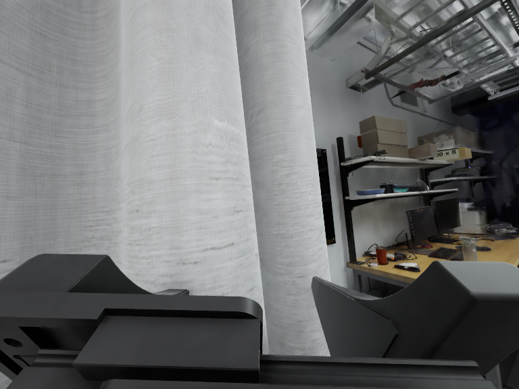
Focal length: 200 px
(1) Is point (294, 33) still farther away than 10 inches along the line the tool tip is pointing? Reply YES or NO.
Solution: NO
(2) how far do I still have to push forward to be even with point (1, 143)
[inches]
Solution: approximately 0.7 inches
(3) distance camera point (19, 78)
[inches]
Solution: approximately 5.4 inches
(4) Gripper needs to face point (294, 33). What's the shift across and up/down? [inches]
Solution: right: 1.1 inches; up: 7.1 inches
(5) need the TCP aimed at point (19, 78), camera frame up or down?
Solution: up
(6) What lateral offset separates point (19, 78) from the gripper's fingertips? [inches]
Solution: left: 6.7 inches
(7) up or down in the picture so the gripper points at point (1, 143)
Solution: up
